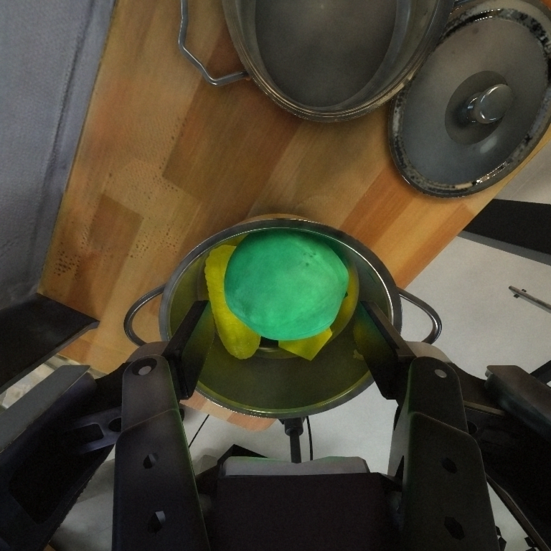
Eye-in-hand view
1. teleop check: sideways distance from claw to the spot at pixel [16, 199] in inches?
left 5.9 in
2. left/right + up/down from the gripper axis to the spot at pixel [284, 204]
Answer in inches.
right 0.1 in, then up 1.9 in
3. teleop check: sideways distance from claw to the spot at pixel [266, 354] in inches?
left 0.5 in
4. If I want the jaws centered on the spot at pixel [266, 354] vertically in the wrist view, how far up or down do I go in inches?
down 3.1 in
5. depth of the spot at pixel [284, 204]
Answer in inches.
around 6.2 in
